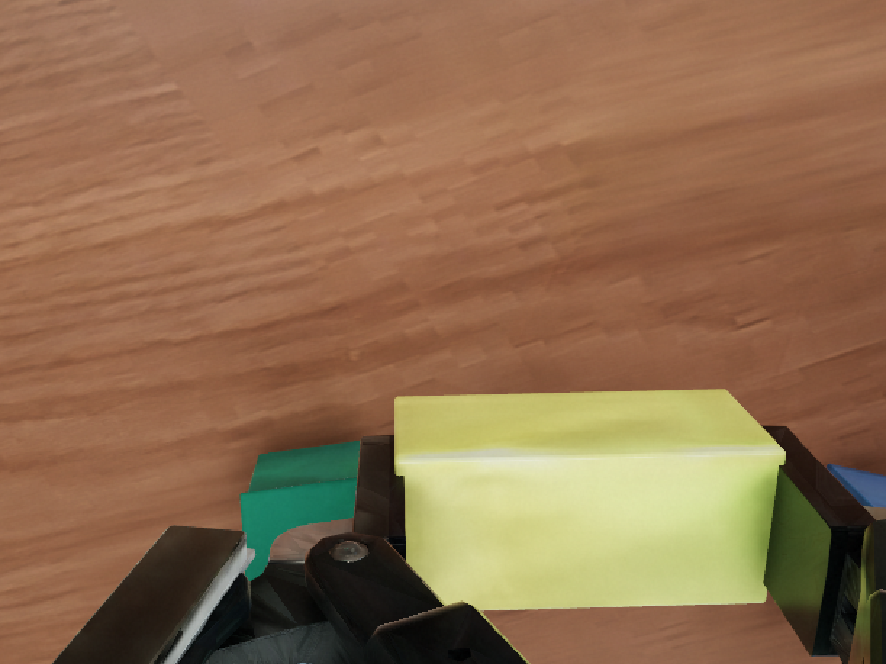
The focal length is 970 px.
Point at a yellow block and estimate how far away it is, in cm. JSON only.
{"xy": [525, 542], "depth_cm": 15.4}
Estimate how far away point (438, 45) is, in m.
0.223
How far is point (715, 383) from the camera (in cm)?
25.6
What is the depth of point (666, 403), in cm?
16.9
